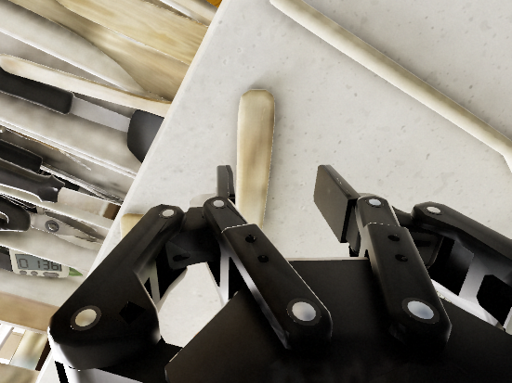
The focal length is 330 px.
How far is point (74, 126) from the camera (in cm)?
38.2
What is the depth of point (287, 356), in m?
0.067
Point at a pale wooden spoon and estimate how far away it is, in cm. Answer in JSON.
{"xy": [385, 70], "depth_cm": 19.5}
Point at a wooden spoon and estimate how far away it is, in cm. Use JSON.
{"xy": [250, 147], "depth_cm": 22.4}
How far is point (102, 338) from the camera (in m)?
0.070
